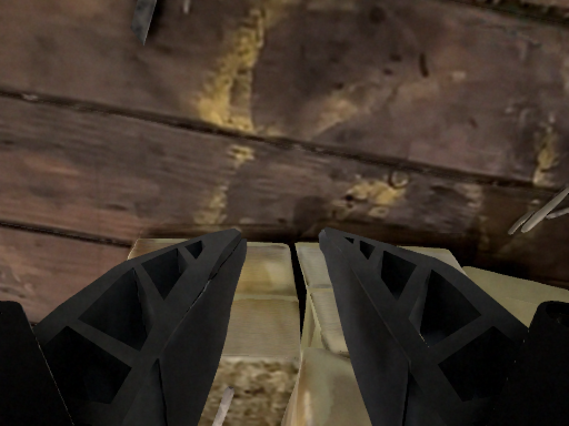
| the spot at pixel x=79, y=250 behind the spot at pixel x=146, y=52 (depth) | 0.060 metres. |
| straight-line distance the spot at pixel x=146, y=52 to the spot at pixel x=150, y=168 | 0.070 metres. |
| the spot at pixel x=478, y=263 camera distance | 0.251 metres. |
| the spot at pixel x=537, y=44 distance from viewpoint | 0.188 metres. |
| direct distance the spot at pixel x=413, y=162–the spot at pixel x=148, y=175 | 0.174 metres. |
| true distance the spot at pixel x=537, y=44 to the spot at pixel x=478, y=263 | 0.143 metres. |
